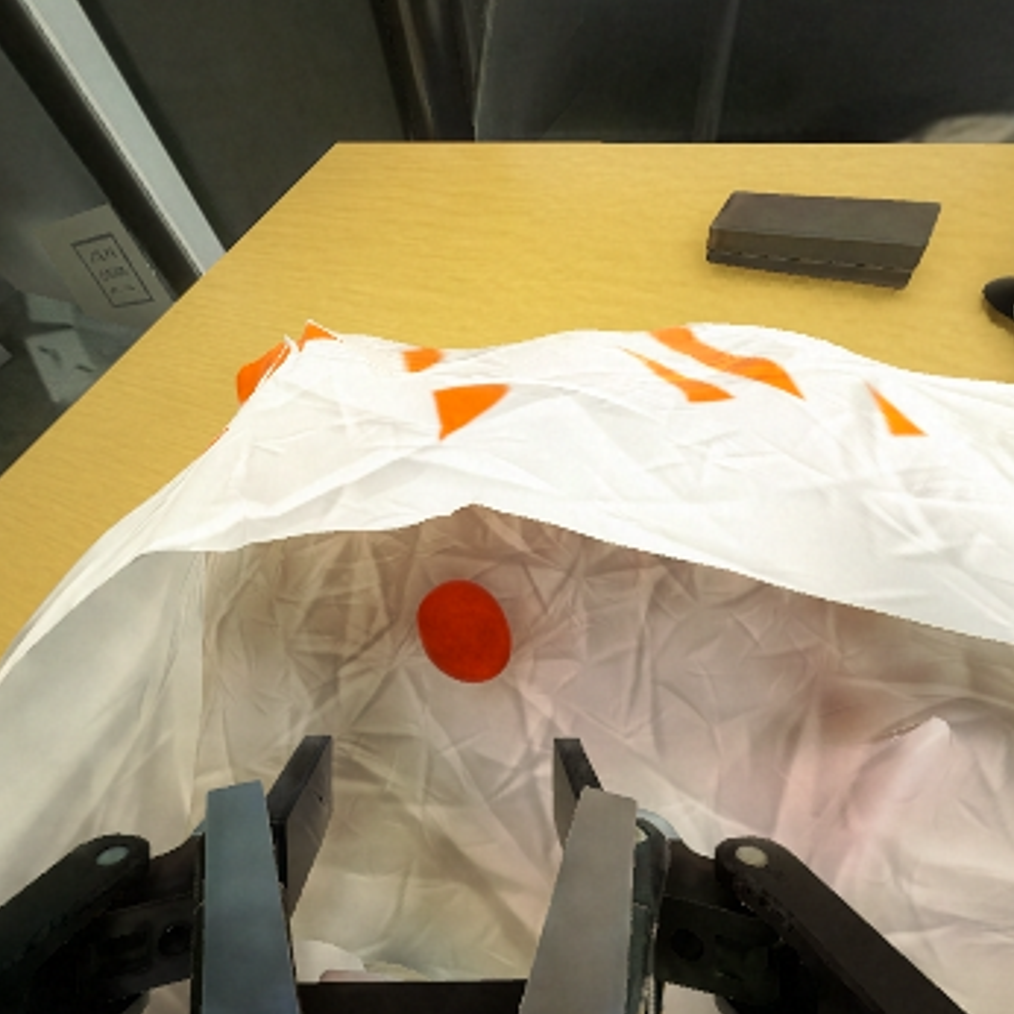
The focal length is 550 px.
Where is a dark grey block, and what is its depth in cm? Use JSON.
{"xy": [883, 238], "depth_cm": 34.3}
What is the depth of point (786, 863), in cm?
9.3
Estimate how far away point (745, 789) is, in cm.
22.1
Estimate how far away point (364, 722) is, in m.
0.26
